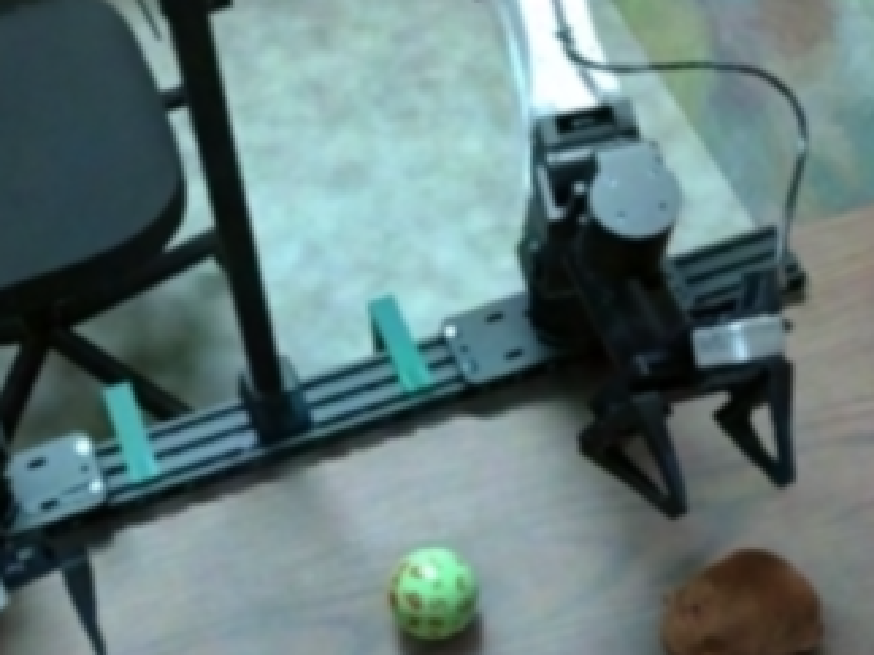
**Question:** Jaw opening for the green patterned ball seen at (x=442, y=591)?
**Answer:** 0.065m.

